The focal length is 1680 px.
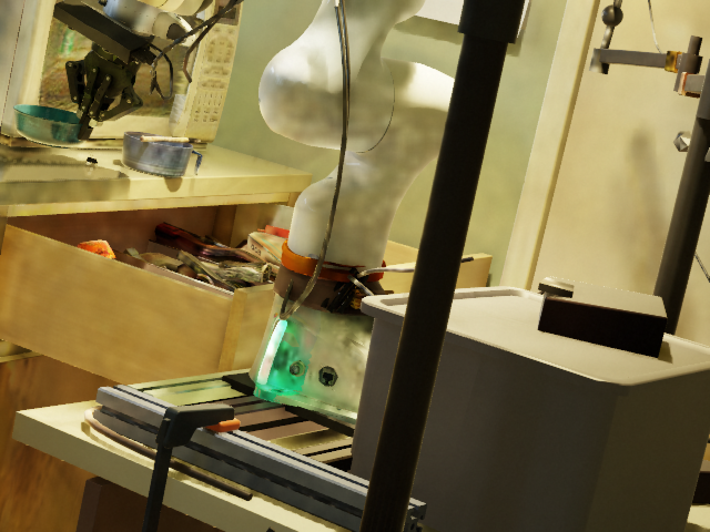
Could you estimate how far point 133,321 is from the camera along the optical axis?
7.183 ft

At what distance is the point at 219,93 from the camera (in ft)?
9.44

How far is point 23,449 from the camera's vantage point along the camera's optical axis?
2.41m

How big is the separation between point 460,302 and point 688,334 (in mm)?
989

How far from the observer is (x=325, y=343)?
6.041ft

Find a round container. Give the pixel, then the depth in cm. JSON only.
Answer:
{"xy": [132, 151], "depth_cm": 252.9}

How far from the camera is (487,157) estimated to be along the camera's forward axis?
111.05 inches

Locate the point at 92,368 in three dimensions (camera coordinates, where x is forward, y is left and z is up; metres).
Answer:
(2.224, 0.348, -0.136)

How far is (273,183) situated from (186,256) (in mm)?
235

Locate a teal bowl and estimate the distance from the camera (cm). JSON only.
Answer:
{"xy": [49, 128], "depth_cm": 233.5}

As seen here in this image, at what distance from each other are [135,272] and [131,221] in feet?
1.95

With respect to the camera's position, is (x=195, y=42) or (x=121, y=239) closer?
(x=195, y=42)

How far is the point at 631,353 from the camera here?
5.674ft

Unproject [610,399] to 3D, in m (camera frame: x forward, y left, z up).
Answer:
(1.554, -0.237, -0.124)

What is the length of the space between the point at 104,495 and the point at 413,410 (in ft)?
1.40

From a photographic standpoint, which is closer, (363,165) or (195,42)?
(363,165)

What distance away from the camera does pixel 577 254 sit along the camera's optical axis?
9.106ft

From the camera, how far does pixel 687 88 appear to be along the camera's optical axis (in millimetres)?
2162
